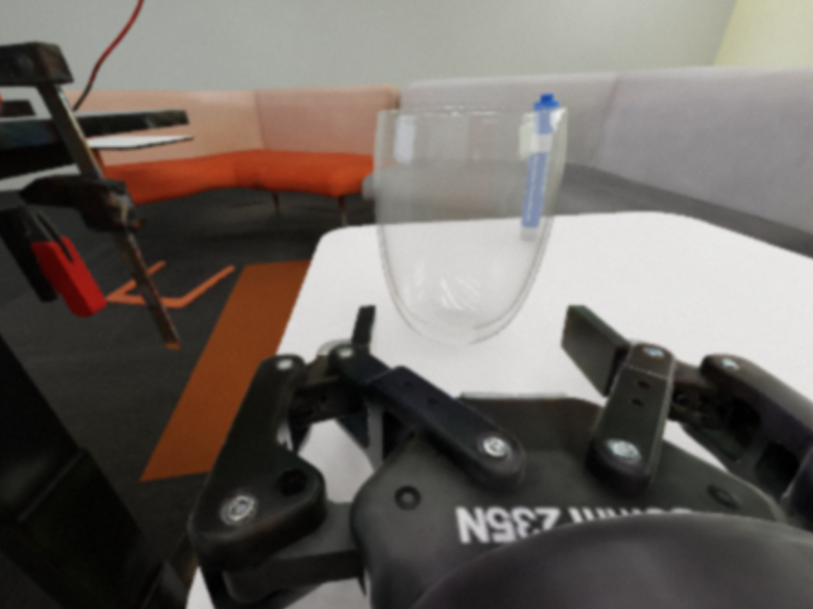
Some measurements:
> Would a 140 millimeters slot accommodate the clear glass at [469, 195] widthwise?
Yes.
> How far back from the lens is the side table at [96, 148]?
1189 millimeters.
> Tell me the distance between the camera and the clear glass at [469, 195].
132 millimeters.
